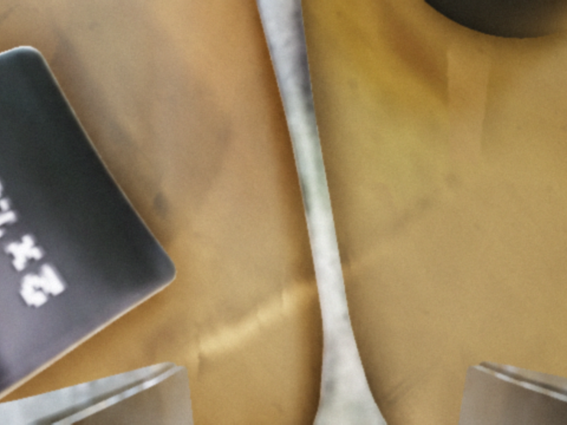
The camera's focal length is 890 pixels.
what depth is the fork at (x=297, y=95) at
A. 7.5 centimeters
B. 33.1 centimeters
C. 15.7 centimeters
C
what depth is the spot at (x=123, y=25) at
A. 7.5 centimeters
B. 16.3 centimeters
B
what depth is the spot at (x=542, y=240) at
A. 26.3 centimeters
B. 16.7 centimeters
B
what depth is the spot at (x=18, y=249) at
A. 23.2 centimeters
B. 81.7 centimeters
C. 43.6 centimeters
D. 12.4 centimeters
D
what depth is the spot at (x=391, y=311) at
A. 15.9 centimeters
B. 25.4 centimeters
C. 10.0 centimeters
A
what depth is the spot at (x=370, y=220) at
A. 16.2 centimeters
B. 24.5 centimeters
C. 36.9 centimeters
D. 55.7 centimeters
A
